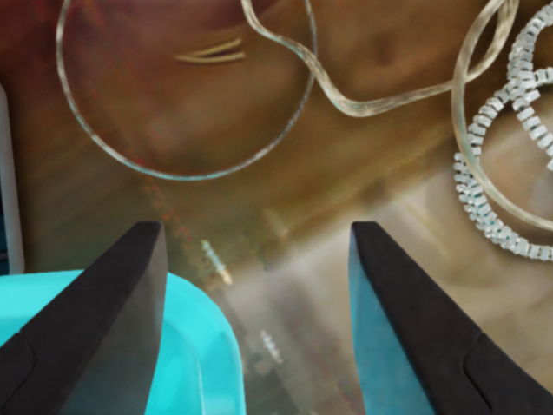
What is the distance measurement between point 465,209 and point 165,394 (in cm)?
12.5

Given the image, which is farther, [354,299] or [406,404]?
[354,299]

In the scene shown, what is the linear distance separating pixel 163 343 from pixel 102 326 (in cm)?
18.0

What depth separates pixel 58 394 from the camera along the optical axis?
0.080 metres

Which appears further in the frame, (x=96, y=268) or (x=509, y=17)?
(x=509, y=17)

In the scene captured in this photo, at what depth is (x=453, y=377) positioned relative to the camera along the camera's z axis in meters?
0.082

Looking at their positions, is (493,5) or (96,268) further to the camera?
(493,5)

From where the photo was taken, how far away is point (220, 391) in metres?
0.152

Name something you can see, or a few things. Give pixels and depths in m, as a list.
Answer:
- gold wavy bangle [300,50]: 0.230 m
- large gold wire bangle [143,169]: 0.261 m

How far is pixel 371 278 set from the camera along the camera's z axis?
0.103 meters

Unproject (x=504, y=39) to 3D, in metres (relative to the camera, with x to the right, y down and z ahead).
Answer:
(0.073, -0.053, 0.237)

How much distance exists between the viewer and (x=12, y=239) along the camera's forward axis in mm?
258

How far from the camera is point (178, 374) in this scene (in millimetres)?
268

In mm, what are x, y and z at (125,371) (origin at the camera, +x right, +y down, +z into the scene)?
(-20, 22, 100)

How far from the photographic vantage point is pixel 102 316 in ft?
0.307

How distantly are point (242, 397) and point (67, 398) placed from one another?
0.265ft

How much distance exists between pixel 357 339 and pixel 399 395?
0.023m

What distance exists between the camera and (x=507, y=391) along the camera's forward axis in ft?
0.262
